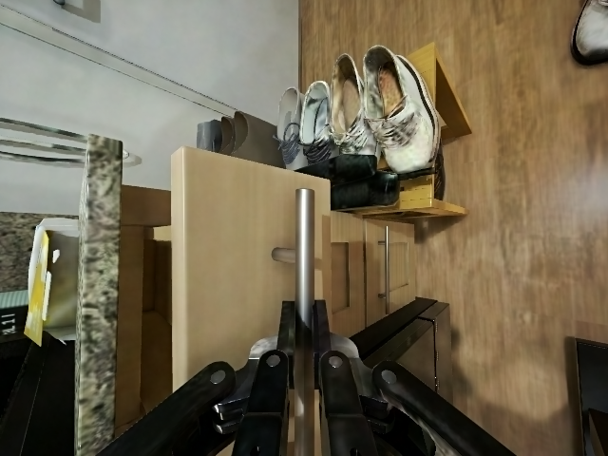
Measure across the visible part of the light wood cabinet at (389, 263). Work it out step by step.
True span ~ 22.5 cm
Opposite edges: (389, 221), (389, 314)
Span in the image = 314 - 221 = 93 px
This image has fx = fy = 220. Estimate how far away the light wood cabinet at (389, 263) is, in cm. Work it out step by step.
Distance from the camera = focal length * true span / span in the image = 220 * 22.5 / 93 = 53.2 cm
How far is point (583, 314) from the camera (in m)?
0.537
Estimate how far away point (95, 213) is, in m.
0.164
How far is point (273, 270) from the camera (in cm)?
13.9
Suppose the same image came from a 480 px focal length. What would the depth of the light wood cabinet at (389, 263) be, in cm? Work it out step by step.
Distance from the camera = focal length * true span / span in the image = 480 * 22.5 / 93 = 116.1 cm
